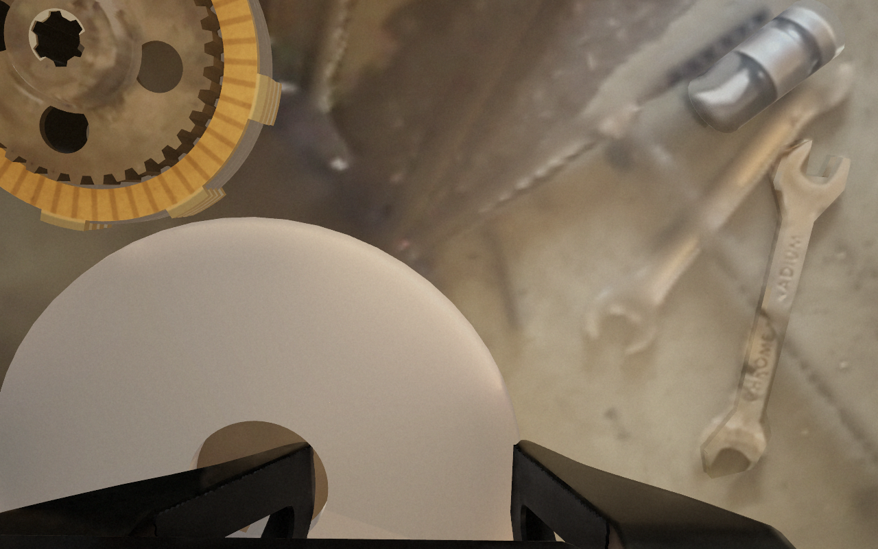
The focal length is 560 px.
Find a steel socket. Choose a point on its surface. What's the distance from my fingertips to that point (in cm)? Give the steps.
Where the fingertips would meet: pixel (412, 466), depth ≈ 13.4 cm
Steel socket: pixel (752, 87), depth ≈ 18.8 cm
Forward = object depth - fingertip depth = 18.8 - 13.4 = 5.4 cm
Right of the fingertips ≈ 11.2 cm
Down from the fingertips ≈ -10.9 cm
Straight-line distance = √(forward² + right² + down²) = √(5.4² + 11.2² + (-10.9)²) = 16.5 cm
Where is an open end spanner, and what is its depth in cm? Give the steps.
Location: (799, 204)
Opposite edges: (722, 476), (811, 176)
Size in the image = √((811 - 722)² + (476 - 176)²) = 313 px
Actual size ≈ 12.6 cm
Distance from the camera = focal length · actual size / size in the image = 560 · 12.6 / 313 = 22.5 cm
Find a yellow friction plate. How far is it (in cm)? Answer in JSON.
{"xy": [235, 106], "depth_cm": 19.4}
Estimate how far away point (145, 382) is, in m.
0.123
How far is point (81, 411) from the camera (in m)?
0.124
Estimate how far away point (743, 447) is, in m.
0.232
